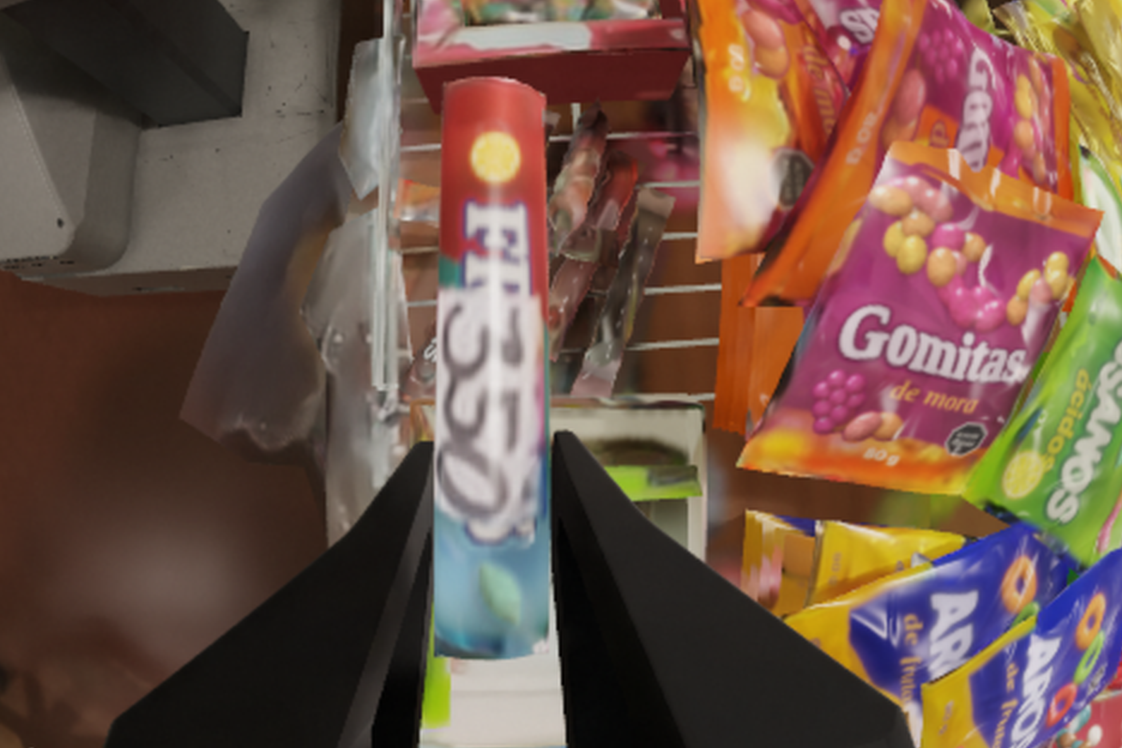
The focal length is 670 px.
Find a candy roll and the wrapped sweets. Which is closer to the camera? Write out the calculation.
Candy roll: at (485, 255), depth ≈ 11.0 cm
Wrapped sweets: at (576, 1), depth ≈ 28.0 cm
Comparison: 11.0 < 28.0
Answer: candy roll
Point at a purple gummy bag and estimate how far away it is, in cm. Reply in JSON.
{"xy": [940, 332], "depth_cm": 18.3}
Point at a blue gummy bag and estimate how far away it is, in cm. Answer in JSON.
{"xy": [1077, 662], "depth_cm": 18.5}
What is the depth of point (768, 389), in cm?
24.4
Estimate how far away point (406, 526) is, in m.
0.08
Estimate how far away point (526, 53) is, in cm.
27.3
